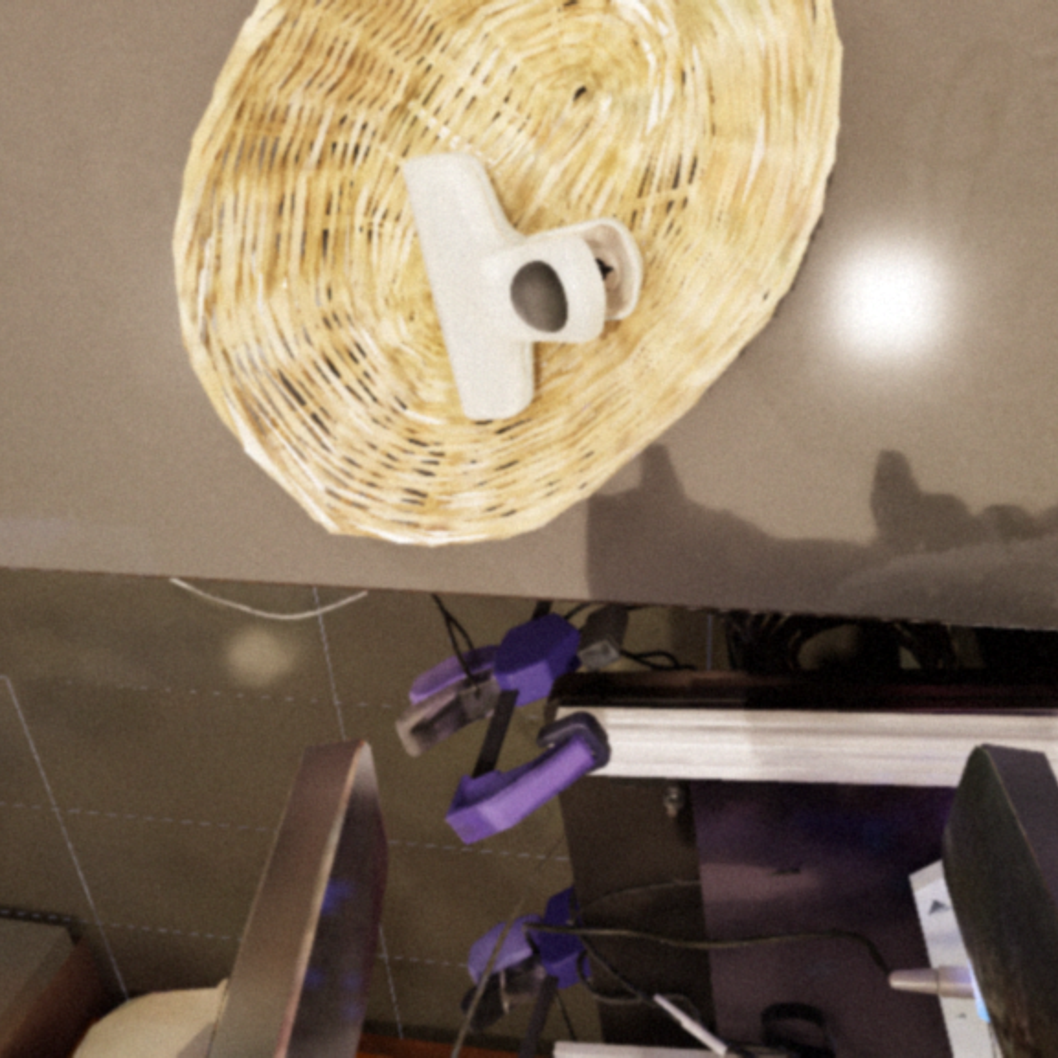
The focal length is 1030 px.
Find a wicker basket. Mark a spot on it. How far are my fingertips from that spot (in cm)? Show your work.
Where the fingertips would meet: pixel (662, 757), depth ~ 12.2 cm
Wicker basket: pixel (777, 56), depth ~ 27.6 cm
Forward = object depth - fingertip depth = 27.6 - 12.2 = 15.4 cm
Right of the fingertips ~ 4.1 cm
Down from the fingertips ~ -15.3 cm
Straight-line distance = sqrt(forward**2 + right**2 + down**2) = sqrt(15.4**2 + 4.1**2 + (-15.3)**2) = 22.1 cm
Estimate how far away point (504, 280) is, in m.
0.315
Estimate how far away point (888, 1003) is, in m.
0.596
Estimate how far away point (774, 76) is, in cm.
27.8
